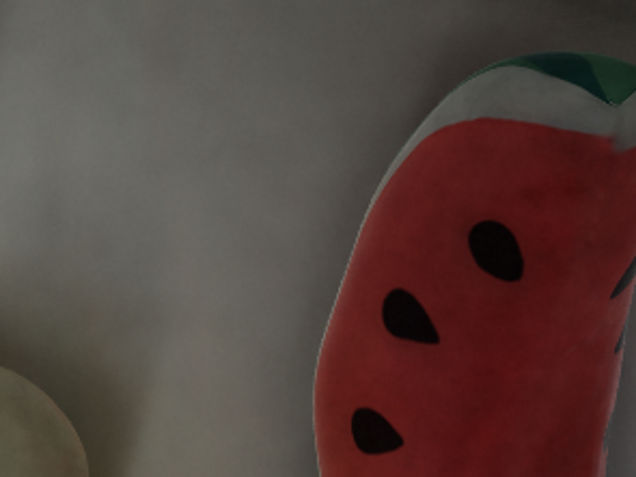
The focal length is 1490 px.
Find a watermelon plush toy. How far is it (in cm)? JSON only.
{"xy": [550, 236], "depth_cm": 22.3}
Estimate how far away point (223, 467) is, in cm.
29.6
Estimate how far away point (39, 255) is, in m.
0.287
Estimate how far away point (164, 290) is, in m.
0.289
